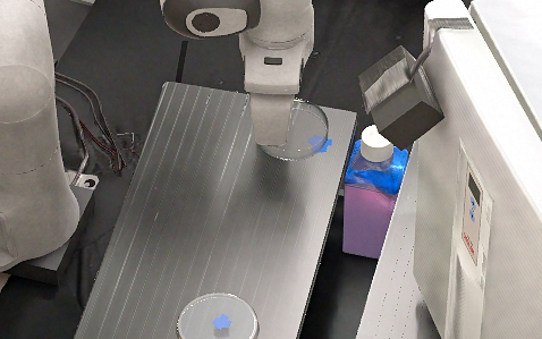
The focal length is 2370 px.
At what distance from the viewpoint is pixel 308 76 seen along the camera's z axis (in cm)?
322.1

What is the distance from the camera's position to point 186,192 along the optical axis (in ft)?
9.434

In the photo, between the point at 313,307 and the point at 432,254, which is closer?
the point at 432,254

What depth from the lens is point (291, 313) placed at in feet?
9.017

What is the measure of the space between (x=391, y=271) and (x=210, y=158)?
0.924 ft

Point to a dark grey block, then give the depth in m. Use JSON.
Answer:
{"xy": [398, 111], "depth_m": 2.416}

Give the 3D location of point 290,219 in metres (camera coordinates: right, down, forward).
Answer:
(0.024, 0.060, 2.845)

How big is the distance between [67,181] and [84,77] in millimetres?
284

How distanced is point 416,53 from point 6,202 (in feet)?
2.167

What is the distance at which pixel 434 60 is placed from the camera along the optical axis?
242.7cm

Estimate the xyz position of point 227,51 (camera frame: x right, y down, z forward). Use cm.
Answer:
(-6.0, -16.2, 325.4)

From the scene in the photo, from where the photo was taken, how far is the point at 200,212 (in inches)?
112.34

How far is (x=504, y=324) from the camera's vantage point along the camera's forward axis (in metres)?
2.428

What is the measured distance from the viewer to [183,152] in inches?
114.93

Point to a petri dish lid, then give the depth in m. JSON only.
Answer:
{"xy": [213, 318], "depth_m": 2.731}

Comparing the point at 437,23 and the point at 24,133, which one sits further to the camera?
the point at 24,133

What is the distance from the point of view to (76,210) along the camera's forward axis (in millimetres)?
3000

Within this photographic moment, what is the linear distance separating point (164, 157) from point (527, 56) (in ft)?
2.217

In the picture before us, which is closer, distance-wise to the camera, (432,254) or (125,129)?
(432,254)
